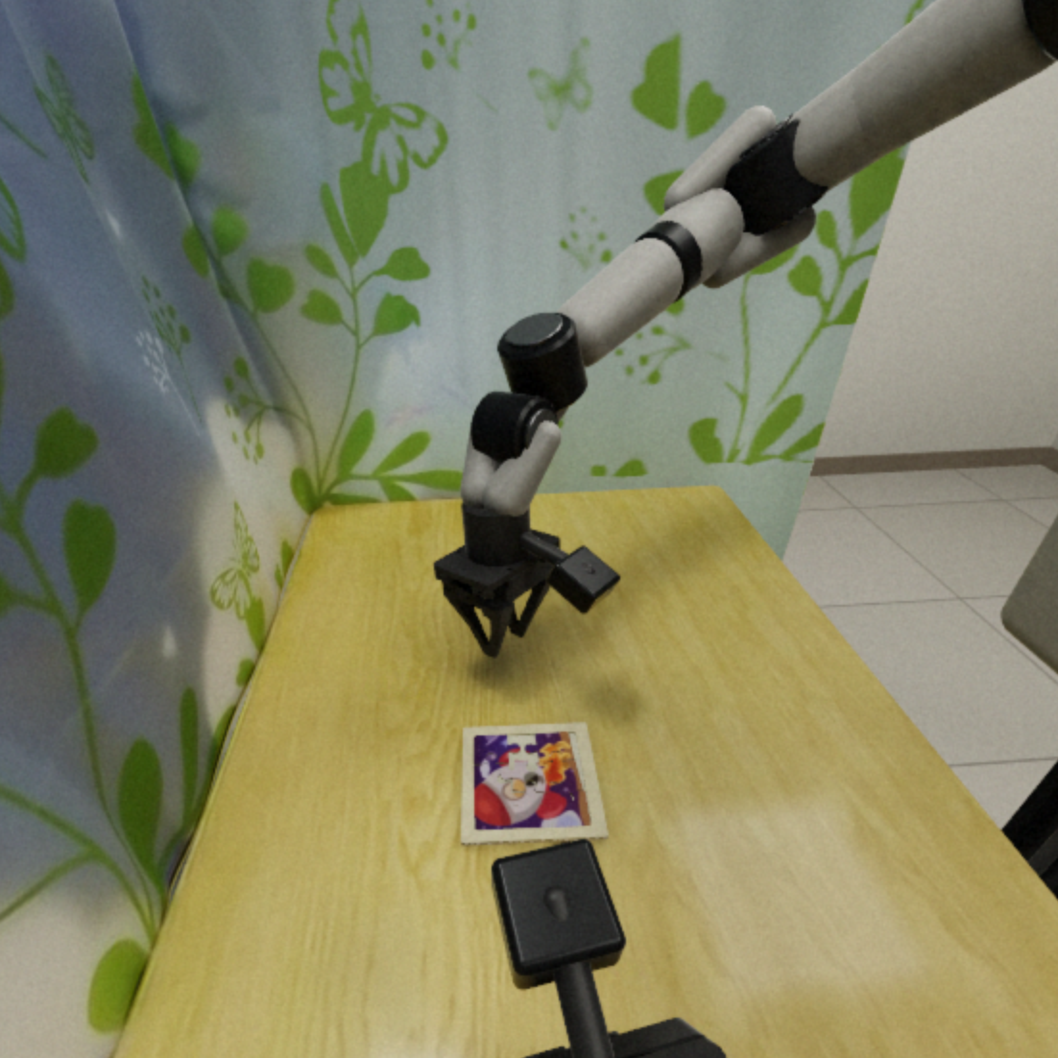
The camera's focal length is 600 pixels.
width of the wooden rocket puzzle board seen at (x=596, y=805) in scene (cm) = 11
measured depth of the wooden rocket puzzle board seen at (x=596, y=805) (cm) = 47
